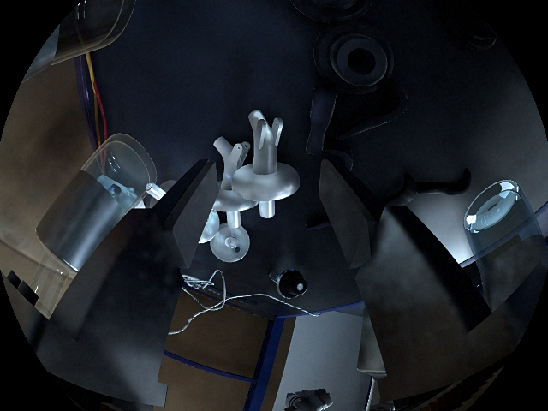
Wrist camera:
In the left-right direction, the point at (211, 78) is displaced from the claw by 2.8 centimeters left.
As far as I can tell, the point at (148, 75) is 7.9 centimeters from the camera.
The lateral offset of the point at (148, 75) from the gripper fingertips is 7.0 centimeters left.
The along-axis distance from the fingertips to the point at (211, 78) works out to 2.9 centimeters.
The point at (271, 86) is at a depth of 7.7 centimeters.
The left/right gap between the gripper fingers and the point at (271, 86) measures 0.2 centimeters right.
